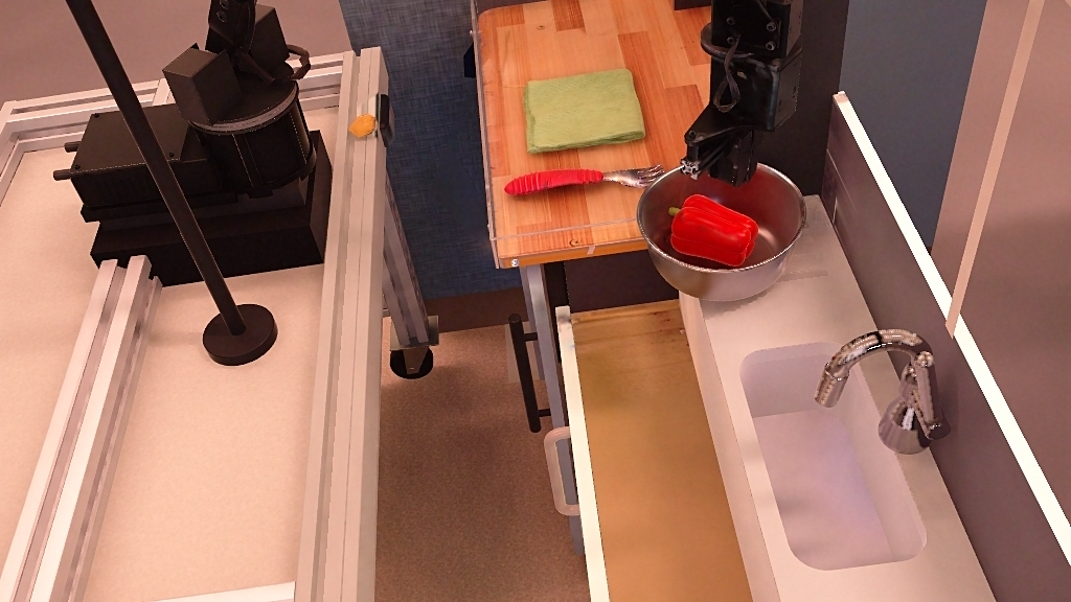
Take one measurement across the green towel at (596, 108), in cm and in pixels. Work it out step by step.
Real span ≈ 10.4 cm
Opposite edges: (526, 117), (640, 103)
Span in the image = sqrt((640 - 526)^2 + (117 - 103)^2) = 115 px
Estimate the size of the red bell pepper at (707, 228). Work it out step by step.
Real span ≈ 6.1 cm
Opposite edges: (673, 218), (753, 243)
Span in the image = sqrt((753 - 673)^2 + (243 - 218)^2) = 84 px
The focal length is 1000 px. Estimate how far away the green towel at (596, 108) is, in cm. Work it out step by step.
Depth = focal length * real span / span in the image = 1000 * 10.4 / 115 = 90.4 cm
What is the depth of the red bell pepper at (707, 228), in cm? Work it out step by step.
Depth = focal length * real span / span in the image = 1000 * 6.1 / 84 = 72.6 cm
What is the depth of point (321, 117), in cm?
105.0
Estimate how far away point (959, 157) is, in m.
1.593
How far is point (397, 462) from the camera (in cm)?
130.3
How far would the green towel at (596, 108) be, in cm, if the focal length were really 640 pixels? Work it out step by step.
Depth = focal length * real span / span in the image = 640 * 10.4 / 115 = 57.9 cm
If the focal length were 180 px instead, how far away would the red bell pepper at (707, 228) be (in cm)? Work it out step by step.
Depth = focal length * real span / span in the image = 180 * 6.1 / 84 = 13.1 cm
